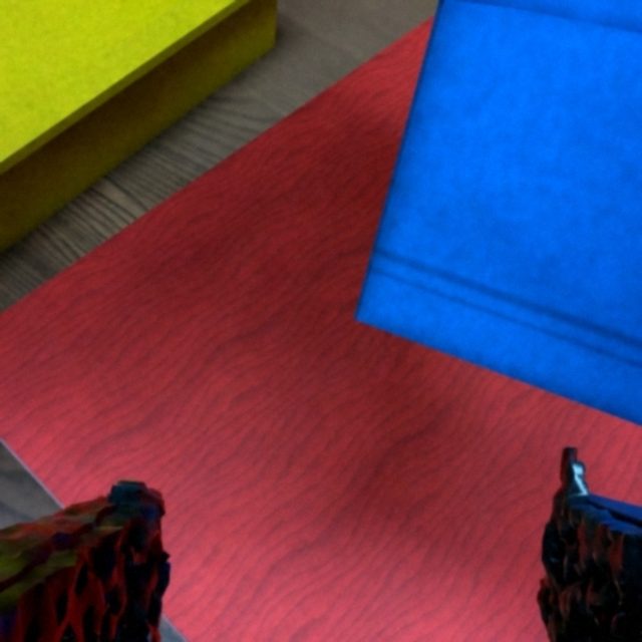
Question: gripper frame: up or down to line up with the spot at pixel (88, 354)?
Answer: Down

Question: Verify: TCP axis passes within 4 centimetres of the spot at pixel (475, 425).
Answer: No

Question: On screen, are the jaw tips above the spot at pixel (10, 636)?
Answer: Yes

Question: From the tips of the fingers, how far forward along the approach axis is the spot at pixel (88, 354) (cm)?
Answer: Roughly 20.3 centimetres

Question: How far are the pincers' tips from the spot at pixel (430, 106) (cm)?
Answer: Roughly 7.9 centimetres

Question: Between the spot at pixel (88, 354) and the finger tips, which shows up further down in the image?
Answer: The finger tips

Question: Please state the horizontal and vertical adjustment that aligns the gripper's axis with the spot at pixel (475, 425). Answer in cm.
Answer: Right: 5.7 centimetres, down: 7.1 centimetres

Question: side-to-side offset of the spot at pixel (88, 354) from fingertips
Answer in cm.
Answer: Left: 10.1 centimetres

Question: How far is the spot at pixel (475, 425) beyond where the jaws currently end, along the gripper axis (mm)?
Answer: Roughly 196 millimetres

